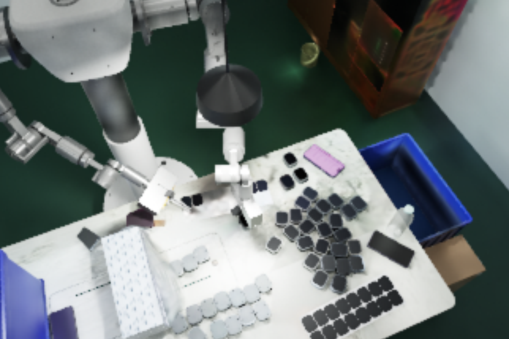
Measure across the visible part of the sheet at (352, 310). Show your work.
Physical span ≈ 35.5 cm
Opposite edges: (306, 335), (396, 287)
Apparent span = sqrt((396 - 306)^2 + (335 - 287)^2) = 102 px
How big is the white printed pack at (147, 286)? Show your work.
Physical span ≈ 37.2 cm
Opposite edges: (134, 225), (157, 332)
Apparent span = sqrt((157 - 134)^2 + (332 - 225)^2) = 109 px
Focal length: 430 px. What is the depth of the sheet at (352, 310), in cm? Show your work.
Depth = focal length * physical span / apparent span = 430 * 35.5 / 102 = 149.7 cm
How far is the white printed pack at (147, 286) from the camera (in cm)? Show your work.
Depth = focal length * physical span / apparent span = 430 * 37.2 / 109 = 146.8 cm
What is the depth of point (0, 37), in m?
1.202
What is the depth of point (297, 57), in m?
3.078
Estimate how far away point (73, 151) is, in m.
1.534
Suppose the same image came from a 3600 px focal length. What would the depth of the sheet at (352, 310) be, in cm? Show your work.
Depth = focal length * physical span / apparent span = 3600 * 35.5 / 102 = 1252.9 cm
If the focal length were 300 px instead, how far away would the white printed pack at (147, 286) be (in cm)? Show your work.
Depth = focal length * physical span / apparent span = 300 * 37.2 / 109 = 102.4 cm
